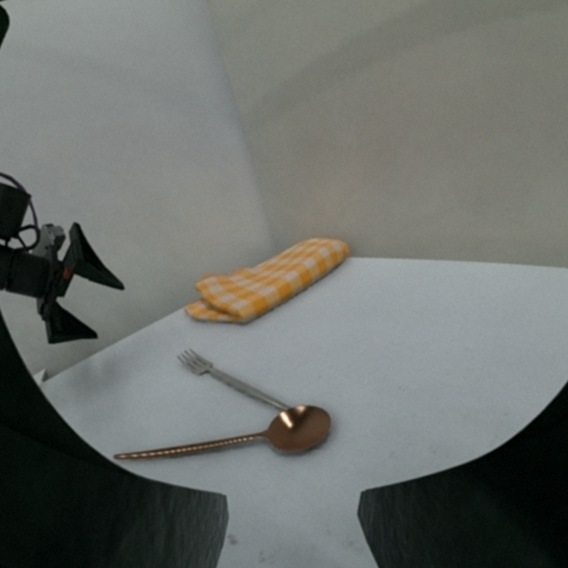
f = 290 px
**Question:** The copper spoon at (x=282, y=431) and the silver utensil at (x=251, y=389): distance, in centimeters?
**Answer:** Around 6.7 centimeters.

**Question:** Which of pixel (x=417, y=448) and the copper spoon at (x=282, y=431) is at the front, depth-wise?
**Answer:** Pixel (x=417, y=448).

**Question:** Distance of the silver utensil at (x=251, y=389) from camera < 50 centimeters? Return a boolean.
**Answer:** True

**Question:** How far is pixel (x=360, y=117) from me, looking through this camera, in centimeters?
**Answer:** Around 48.9 centimeters.

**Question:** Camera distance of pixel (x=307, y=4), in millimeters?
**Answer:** Around 413 millimeters.

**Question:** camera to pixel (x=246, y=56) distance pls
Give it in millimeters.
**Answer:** Around 615 millimeters.

